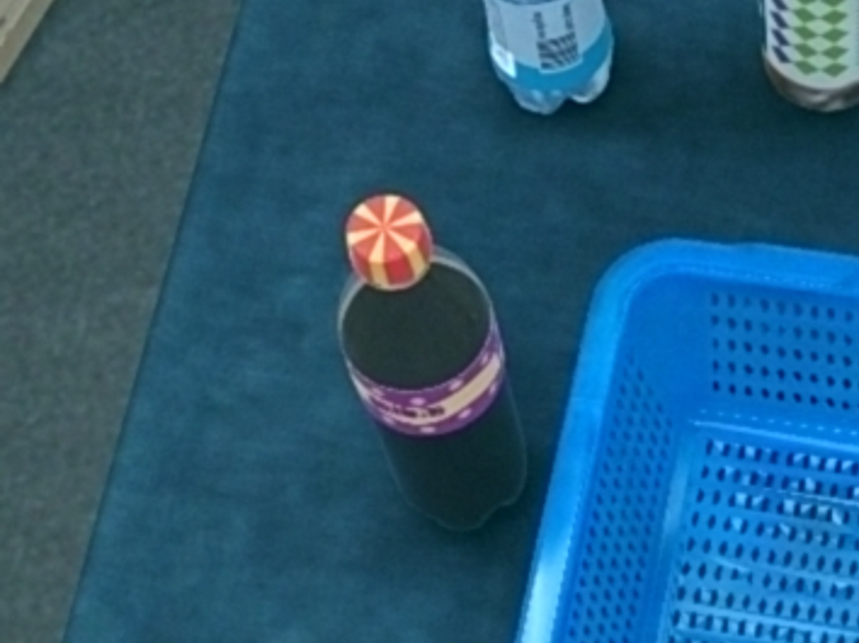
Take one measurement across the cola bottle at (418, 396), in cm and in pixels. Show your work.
Physical size ≈ 6.0 cm
Endpoints: (369, 412), (506, 370)
Size in the image = √((506 − 369)² + (412 − 370)²) = 143 px
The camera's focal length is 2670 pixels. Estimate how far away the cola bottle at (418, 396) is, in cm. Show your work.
Distance = focal length × physical size / size in the image = 2670 × 6.0 / 143 = 112.0 cm
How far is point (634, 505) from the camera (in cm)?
118.4
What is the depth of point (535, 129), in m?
1.319
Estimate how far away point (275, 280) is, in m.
1.286
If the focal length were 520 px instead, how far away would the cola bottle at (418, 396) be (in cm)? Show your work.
Distance = focal length × physical size / size in the image = 520 × 6.0 / 143 = 21.8 cm
